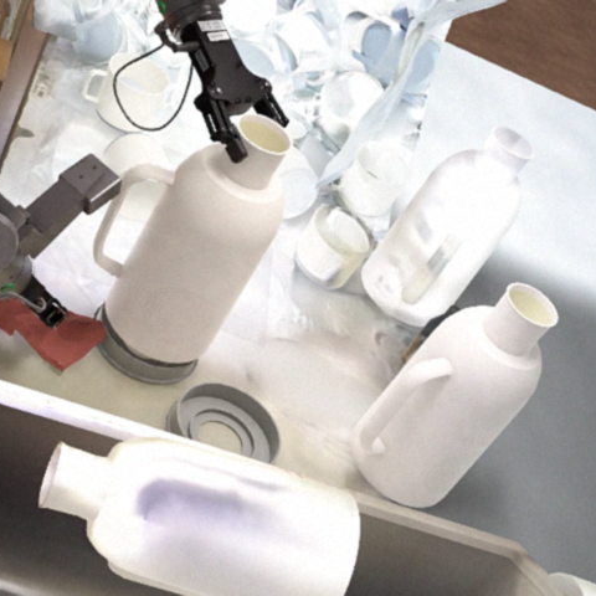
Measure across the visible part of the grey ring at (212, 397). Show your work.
True size: about 12.7 cm
Opposite edges: (175, 401), (280, 434)
Size in the image = sqrt((280 - 175)^2 + (434 - 401)^2) = 110 px
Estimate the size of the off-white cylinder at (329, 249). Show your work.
True size: about 11.3 cm
Opposite edges: (309, 281), (354, 214)
Size in the image = sqrt((354 - 309)^2 + (281 - 214)^2) = 81 px
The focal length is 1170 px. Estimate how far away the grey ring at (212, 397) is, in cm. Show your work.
Distance from the camera = focal length * true size / size in the image = 1170 * 12.7 / 110 = 135.1 cm
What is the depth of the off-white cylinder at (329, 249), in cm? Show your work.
Distance from the camera = focal length * true size / size in the image = 1170 * 11.3 / 81 = 163.2 cm
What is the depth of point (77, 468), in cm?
103.5
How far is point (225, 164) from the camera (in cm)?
117.2
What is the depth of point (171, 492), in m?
1.020
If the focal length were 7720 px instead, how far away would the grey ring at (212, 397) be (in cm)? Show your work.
Distance from the camera = focal length * true size / size in the image = 7720 * 12.7 / 110 = 891.3 cm
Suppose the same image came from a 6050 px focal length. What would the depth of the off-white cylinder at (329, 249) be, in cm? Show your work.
Distance from the camera = focal length * true size / size in the image = 6050 * 11.3 / 81 = 844.0 cm
